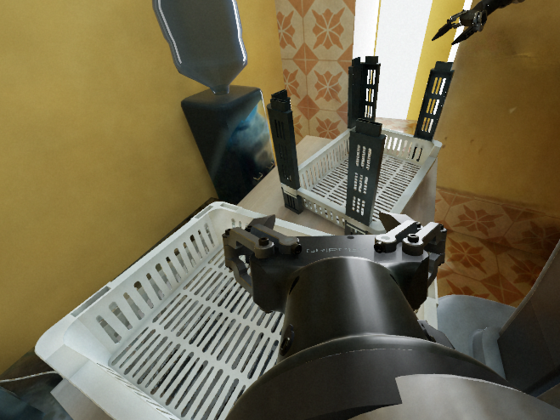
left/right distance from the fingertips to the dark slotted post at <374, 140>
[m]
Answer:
0.078 m right
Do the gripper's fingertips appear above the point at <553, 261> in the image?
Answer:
yes
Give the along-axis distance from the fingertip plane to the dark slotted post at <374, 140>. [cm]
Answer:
12.0 cm
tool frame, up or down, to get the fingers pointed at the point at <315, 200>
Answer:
down
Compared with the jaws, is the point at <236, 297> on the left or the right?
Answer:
left
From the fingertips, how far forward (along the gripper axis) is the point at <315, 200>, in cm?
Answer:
28.5 cm
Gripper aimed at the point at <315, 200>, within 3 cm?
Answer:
no
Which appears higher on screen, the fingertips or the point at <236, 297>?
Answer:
the fingertips
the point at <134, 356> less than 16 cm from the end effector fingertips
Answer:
no
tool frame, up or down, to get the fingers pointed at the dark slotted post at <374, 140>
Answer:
up
